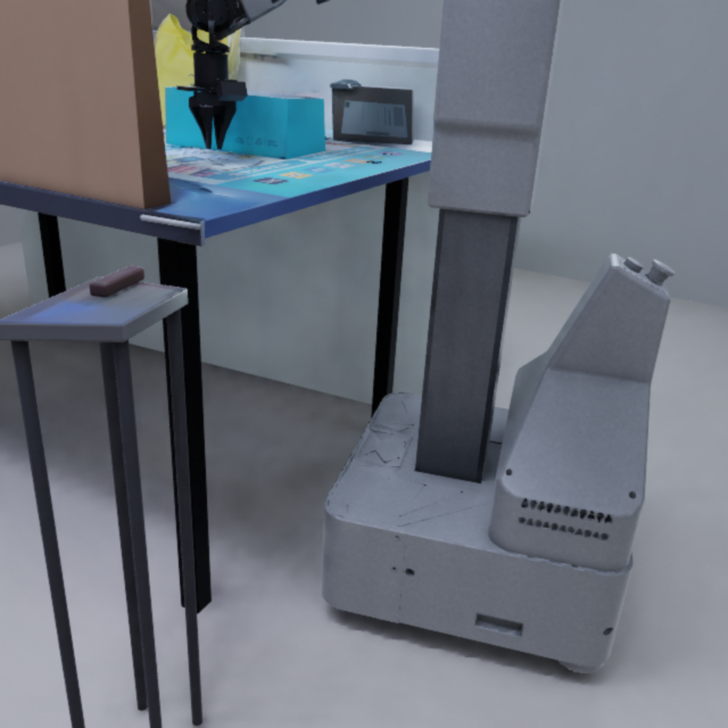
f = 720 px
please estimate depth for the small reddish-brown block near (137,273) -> About 823 mm
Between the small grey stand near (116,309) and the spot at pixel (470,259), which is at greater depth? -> The spot at pixel (470,259)
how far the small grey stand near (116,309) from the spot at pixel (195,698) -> About 629 mm
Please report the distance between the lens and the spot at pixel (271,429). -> About 1915 mm
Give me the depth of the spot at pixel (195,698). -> About 1060 mm
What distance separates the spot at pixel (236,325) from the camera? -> About 2177 mm
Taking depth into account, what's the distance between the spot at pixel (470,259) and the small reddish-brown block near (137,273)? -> About 541 mm
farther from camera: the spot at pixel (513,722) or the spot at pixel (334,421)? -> The spot at pixel (334,421)
